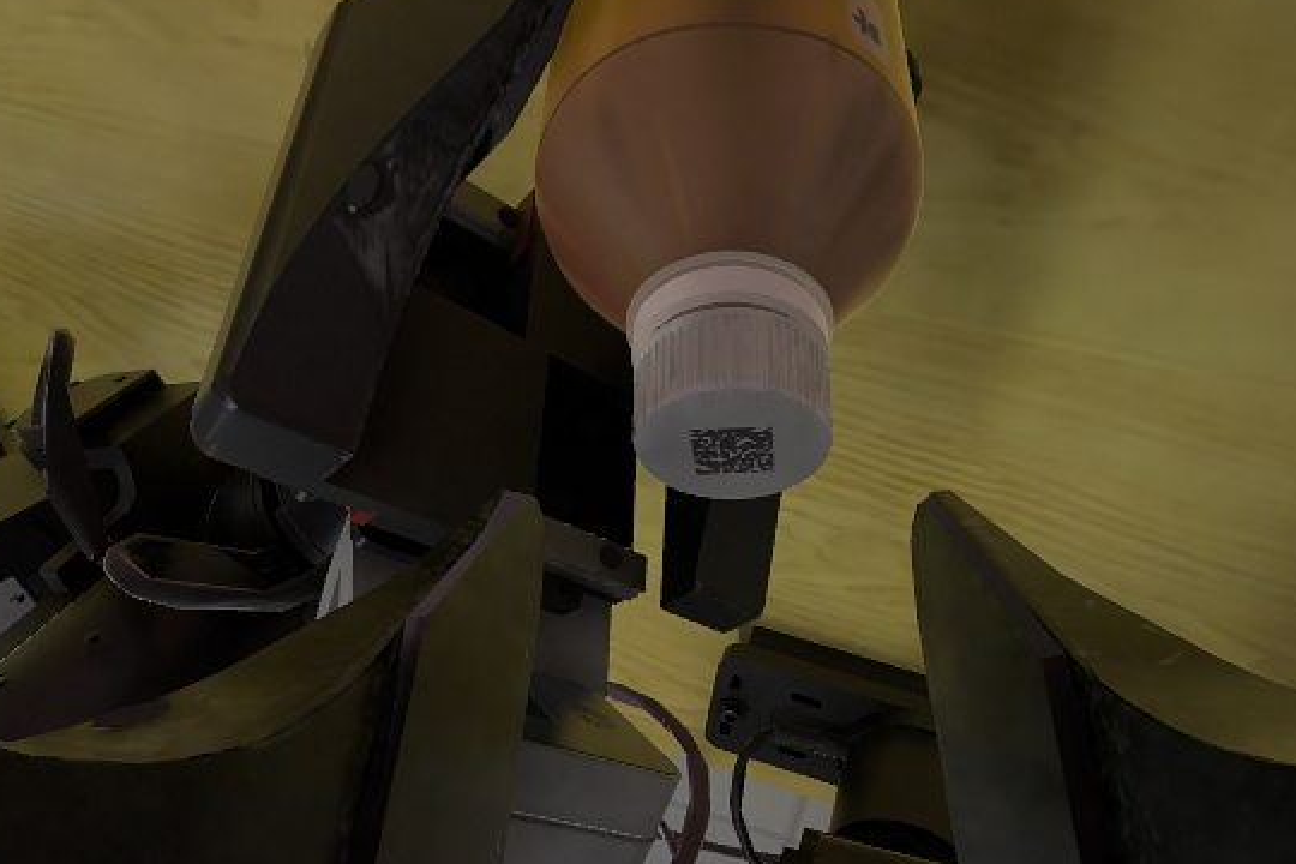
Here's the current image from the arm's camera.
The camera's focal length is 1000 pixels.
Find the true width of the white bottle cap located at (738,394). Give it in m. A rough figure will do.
0.03 metres.
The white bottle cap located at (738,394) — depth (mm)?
132 millimetres.
